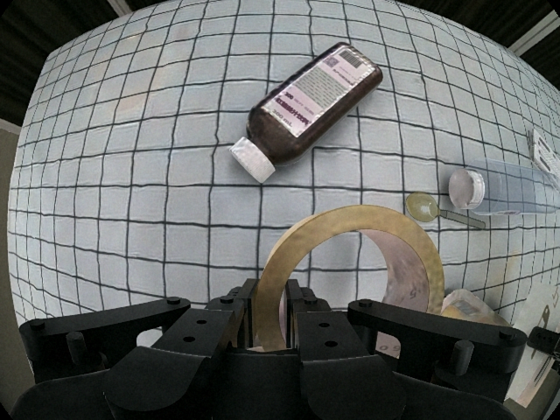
Which one is farther, camera-wise: the translucent spoon located at x=412, y=202 or the dark brown bottle located at x=276, y=117? Tell me briefly. The translucent spoon, it's more distant.
Please tell me the depth of the tape roll located at x=422, y=270 as seen from the camera. Roughly is fine. Tell me briefly. It's roughly 10 cm from the lens.
how far away is pixel x=120, y=49 from the camera in this shot
Roughly is fine. Tell me briefly. Looks like 23 cm.
In this image, is pixel x=290, y=213 over 46 cm away from the camera? (Y/N) N
how far between pixel x=282, y=279 and the tape roll located at x=422, y=270
Roughly is fine. Tell me briefly. I get 7 cm.
Give me the direct distance from the dark brown bottle located at x=276, y=117 to the translucent spoon located at x=412, y=202. Roughly is fine. Tell me briefly. Approximately 15 cm.
How far into the scene is pixel x=282, y=279, counting from the camera? Roughly is fine. Tell me briefly. About 10 cm.
Please determine how far apart pixel x=341, y=184 and pixel x=120, y=49 are. Roughly is fine. Tell me briefly. I get 36 cm.
